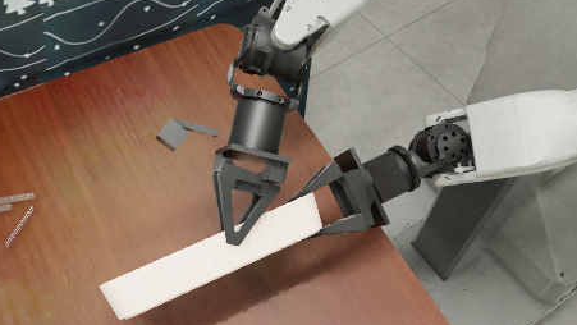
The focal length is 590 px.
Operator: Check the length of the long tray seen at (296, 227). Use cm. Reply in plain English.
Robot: around 24.5 cm
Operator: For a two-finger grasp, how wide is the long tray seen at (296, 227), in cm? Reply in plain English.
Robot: It measures about 4.4 cm.
